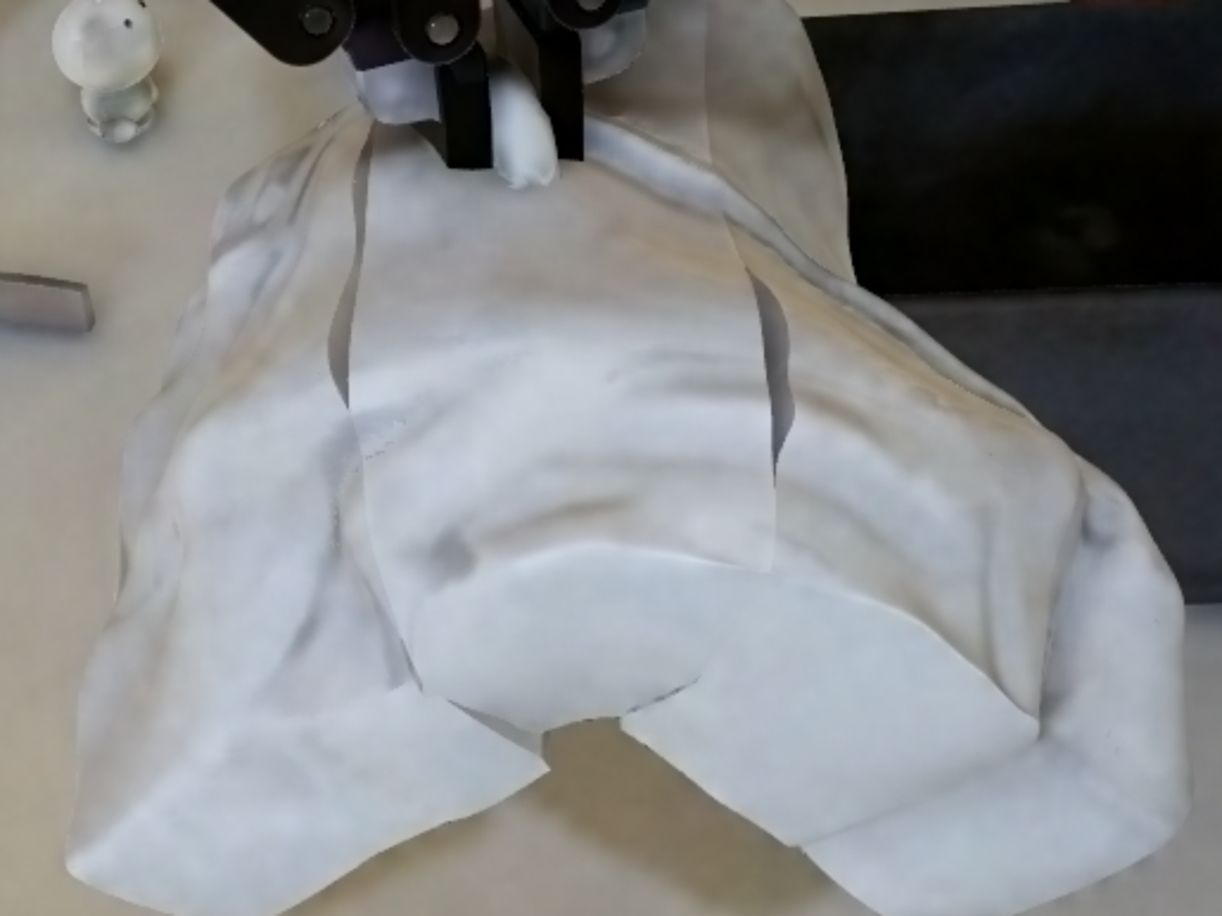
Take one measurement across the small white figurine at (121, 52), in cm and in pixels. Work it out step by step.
Real size: about 4.3 cm
Edge pixels: (71, 78), (160, 33)
Size in the image = sqrt((160 - 71)^2 + (78 - 33)^2) = 100 px
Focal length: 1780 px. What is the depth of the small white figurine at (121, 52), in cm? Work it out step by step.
Depth = focal length * real size / size in the image = 1780 * 4.3 / 100 = 76.5 cm
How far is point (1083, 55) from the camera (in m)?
0.590
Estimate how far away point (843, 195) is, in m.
0.330
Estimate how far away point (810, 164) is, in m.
0.317
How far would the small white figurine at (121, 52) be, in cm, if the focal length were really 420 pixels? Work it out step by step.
Depth = focal length * real size / size in the image = 420 * 4.3 / 100 = 18.1 cm
